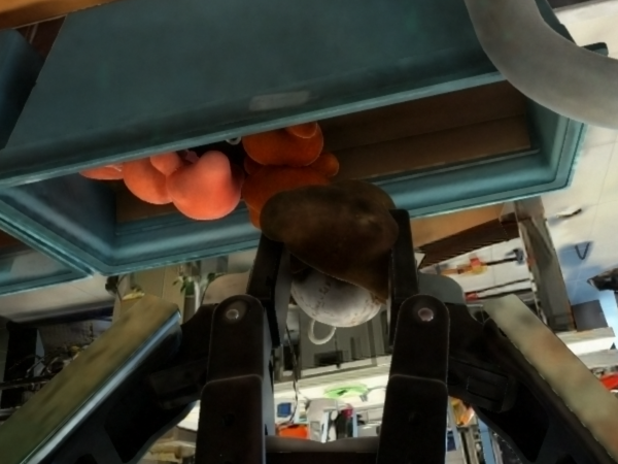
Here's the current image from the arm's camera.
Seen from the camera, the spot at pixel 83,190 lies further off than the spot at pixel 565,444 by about 19.2 centimetres.
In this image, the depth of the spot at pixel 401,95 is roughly 18.8 centimetres.
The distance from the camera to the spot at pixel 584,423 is 9.4 centimetres.
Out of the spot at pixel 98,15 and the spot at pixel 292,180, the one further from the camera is the spot at pixel 98,15.
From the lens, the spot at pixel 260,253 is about 14.5 centimetres away.
